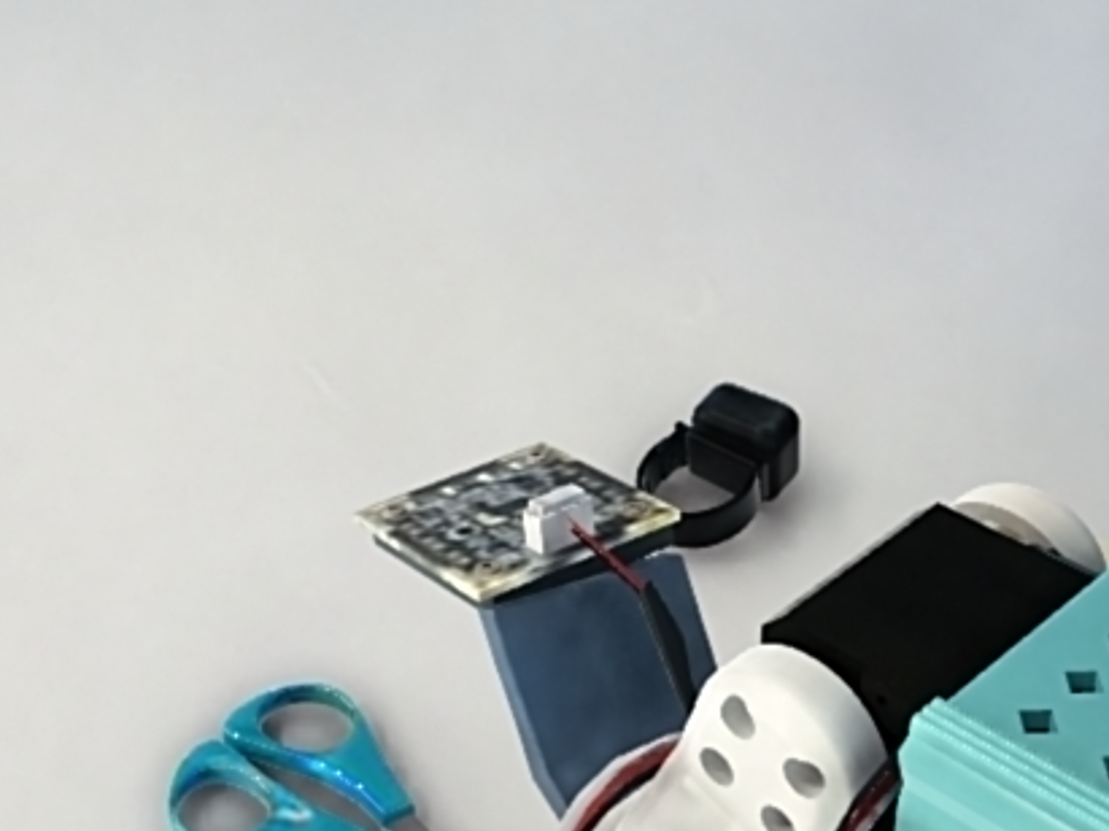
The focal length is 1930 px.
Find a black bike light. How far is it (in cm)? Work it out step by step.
Location: (735, 427)
Opposite edges: (677, 422), (759, 504)
Apparent size = √((759 − 677)² + (504 − 422)²) = 116 px
Physical size ≈ 3.4 cm
Depth = focal length × physical size ÷ apparent size = 1930 × 3.4 ÷ 116 = 56.6 cm
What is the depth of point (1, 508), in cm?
54.9
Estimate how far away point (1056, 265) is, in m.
0.646
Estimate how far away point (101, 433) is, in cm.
57.2
